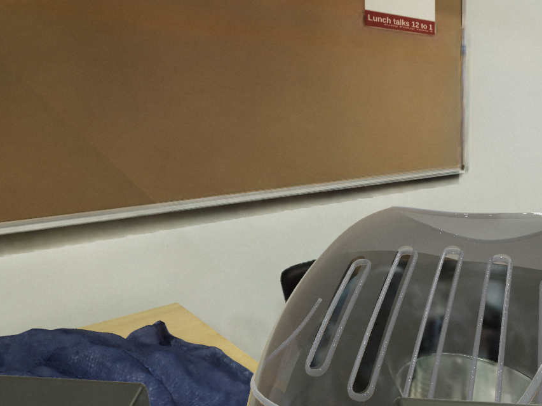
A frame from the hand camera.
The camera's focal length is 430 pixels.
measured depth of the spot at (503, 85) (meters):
1.46
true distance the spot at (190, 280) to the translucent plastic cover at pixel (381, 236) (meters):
0.79
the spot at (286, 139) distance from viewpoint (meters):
0.98
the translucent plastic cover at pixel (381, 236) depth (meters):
0.15
